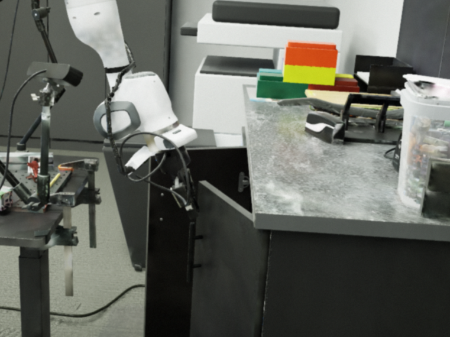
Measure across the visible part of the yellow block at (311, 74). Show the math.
Actual size ≈ 19.3 cm
Opposite edges: (282, 71), (334, 77)
Size in pixels = √((334 − 282)² + (77 − 71)²) = 52 px
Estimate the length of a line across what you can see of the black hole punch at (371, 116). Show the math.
Actual size ≈ 13.9 cm
Opposite edges: (370, 142), (373, 95)
Size in pixels = √((373 − 370)² + (142 − 95)²) = 47 px
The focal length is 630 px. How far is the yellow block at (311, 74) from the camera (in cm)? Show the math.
Distance = focal length × actual size / size in pixels = 630 × 19.3 / 52 = 233.8 cm
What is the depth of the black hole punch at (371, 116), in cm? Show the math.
Distance = focal length × actual size / size in pixels = 630 × 13.9 / 47 = 186.3 cm
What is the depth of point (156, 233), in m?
1.840
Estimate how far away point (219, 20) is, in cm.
289.1
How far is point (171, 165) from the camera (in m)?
1.446
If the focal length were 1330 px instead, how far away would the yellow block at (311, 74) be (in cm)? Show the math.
Distance = focal length × actual size / size in pixels = 1330 × 19.3 / 52 = 493.6 cm
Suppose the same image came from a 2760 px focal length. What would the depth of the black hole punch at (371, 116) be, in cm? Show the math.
Distance = focal length × actual size / size in pixels = 2760 × 13.9 / 47 = 816.3 cm
